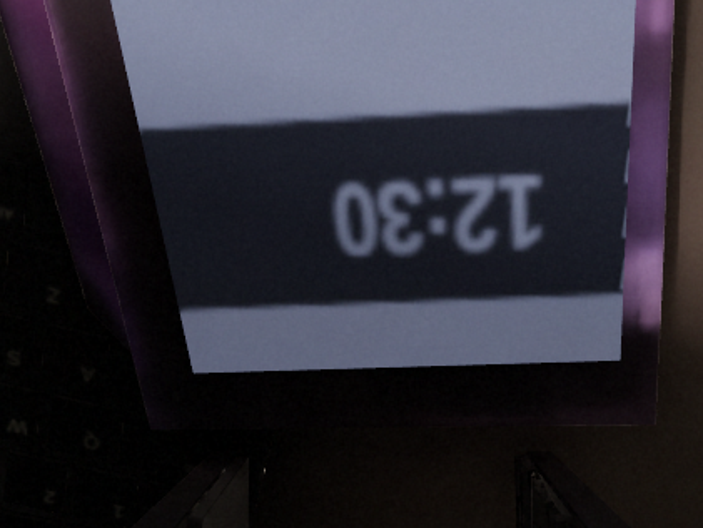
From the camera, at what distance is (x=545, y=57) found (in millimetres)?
127

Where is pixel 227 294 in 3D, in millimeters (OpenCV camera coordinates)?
(-25, 6, 145)

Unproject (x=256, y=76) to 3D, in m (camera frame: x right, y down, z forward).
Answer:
(-0.018, -0.035, 0.132)

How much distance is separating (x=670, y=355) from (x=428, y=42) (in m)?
0.111

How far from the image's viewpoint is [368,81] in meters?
0.131

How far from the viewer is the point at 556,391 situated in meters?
0.151

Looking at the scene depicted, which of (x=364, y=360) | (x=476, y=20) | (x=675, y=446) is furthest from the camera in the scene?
(x=675, y=446)

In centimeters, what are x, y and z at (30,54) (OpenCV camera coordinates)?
(-6.5, -4.3, 14.7)

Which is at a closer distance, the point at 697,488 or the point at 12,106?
the point at 12,106

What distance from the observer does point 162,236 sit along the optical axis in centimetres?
14.6

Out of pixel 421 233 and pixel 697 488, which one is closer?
pixel 421 233

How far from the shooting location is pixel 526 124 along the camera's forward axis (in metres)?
0.131

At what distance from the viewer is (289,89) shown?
132mm

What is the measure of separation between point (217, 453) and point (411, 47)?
0.109m

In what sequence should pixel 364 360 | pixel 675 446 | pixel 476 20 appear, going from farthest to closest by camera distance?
pixel 675 446
pixel 364 360
pixel 476 20

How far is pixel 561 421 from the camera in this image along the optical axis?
0.153 meters

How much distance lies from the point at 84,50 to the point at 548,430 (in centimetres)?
14.8

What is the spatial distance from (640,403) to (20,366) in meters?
0.145

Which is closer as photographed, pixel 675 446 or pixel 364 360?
pixel 364 360

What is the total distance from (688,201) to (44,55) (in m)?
0.150

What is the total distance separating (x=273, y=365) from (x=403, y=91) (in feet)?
0.203

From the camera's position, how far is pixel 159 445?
0.599ft

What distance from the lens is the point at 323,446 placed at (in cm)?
19.9
